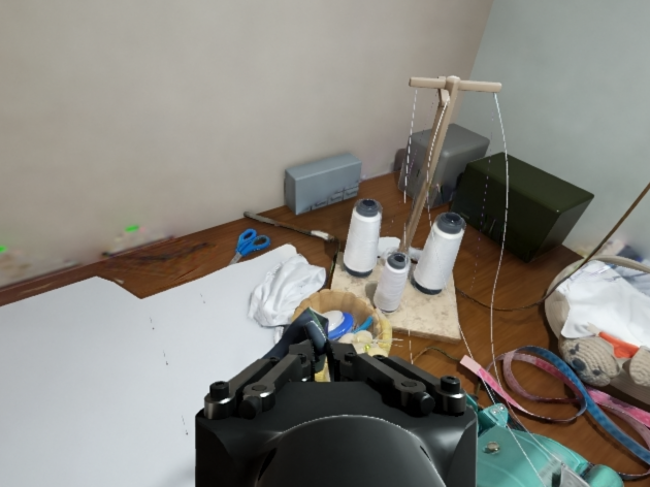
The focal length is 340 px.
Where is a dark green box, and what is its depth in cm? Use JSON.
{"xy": [535, 210], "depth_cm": 71.0}
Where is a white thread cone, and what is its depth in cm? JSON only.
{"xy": [452, 233], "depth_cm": 57.8}
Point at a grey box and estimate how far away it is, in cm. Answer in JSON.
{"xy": [314, 189], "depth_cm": 86.8}
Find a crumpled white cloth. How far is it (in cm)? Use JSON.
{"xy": [294, 280], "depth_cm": 66.9}
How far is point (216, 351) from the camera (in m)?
0.59
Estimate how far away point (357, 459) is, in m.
0.07
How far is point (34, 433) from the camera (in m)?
0.48
